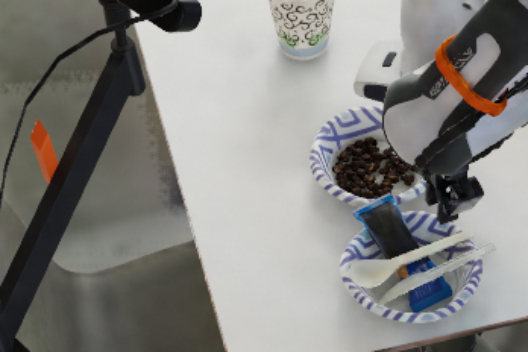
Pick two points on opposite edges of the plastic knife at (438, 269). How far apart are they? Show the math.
Real size ≈ 13.1 cm
Edge pixels: (383, 296), (493, 243)
Apparent size = √((493 - 383)² + (296 - 243)²) = 122 px
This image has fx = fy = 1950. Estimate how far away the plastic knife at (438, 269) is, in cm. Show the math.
Depth = focal length · real size / apparent size = 1950 · 13.1 / 122 = 209.4 cm
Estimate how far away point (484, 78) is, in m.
1.652
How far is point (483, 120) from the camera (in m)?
1.755
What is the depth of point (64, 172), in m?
1.689
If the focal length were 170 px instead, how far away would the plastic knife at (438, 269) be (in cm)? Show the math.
Depth = focal length · real size / apparent size = 170 · 13.1 / 122 = 18.3 cm
